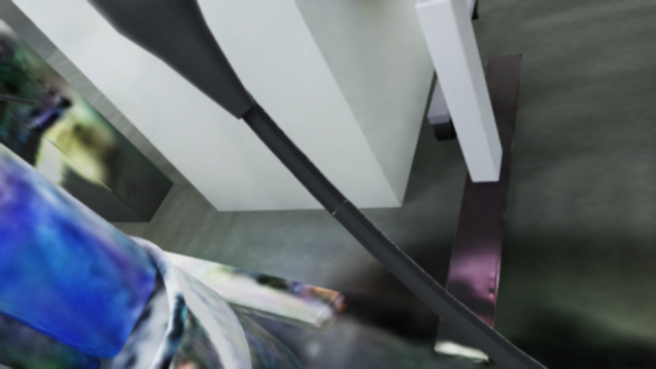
| the spot at pixel [268, 220] distance to camera (inches) | 43.1 |
| estimated depth of the spot at pixel [595, 73] (inches) | 36.9 |
| line length the spot at pixel [436, 55] to the spot at pixel [354, 242] (inches) | 17.3 |
| the spot at pixel [354, 242] distance from lens (inches) | 36.5 |
| farther from lens, the spot at pixel [305, 236] or the spot at pixel [436, 55] | spot at pixel [305, 236] |
| the spot at pixel [615, 7] depth (from camera) (inches) | 41.0 |
| depth of the spot at pixel [625, 9] (inches) | 40.2 |
| distance from the spot at pixel [615, 7] to the spot at pixel [268, 220] (inches) | 39.4 |
